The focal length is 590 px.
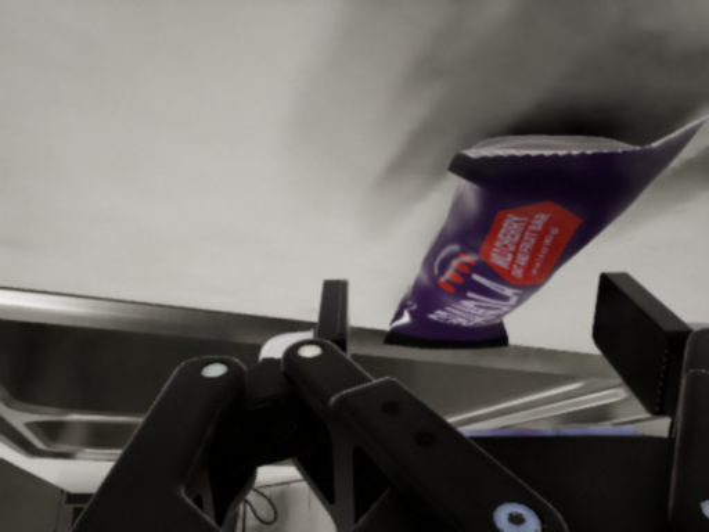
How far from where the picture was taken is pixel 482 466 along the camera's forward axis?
0.079m

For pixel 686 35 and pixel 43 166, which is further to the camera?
pixel 43 166

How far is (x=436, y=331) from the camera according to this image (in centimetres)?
23.3

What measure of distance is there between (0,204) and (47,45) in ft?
0.253

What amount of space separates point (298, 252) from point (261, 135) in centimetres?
6.8

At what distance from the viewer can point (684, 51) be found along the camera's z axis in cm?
11.4

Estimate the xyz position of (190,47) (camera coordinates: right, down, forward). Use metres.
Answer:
(-0.032, -0.042, 0.113)

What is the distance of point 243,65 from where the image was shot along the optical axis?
0.118m

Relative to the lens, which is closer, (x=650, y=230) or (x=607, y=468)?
(x=607, y=468)

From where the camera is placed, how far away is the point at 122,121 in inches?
5.29

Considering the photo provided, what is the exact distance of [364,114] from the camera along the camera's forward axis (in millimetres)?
132

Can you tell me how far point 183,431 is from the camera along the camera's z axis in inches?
3.70

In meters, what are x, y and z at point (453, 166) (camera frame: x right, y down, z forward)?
(0.021, -0.021, 0.125)

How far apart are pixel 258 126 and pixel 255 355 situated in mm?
557

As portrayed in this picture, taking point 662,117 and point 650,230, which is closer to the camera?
point 662,117

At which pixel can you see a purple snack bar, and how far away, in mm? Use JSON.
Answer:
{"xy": [489, 227], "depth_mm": 146}

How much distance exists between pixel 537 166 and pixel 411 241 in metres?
0.071

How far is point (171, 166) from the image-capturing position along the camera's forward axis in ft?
0.498
